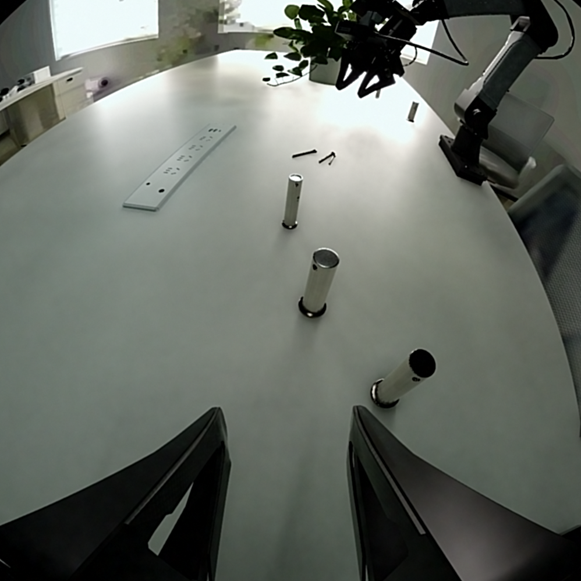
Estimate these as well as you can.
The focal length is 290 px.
For the long white strip at x=163, y=189 and the silver metal pin at x=319, y=279, whose distance to the camera is larger? Answer in a sentence. The long white strip is the more distant one.
For the green potted plant at x=314, y=42 and the surface at x=534, y=468, whose distance to the camera is larger? Answer in a sentence. The green potted plant at x=314, y=42 is the more distant one.
For the surface at x=169, y=103 and the surface at x=479, y=283, whose distance to the camera is larger? Answer in a sentence. The surface at x=169, y=103 is the more distant one.
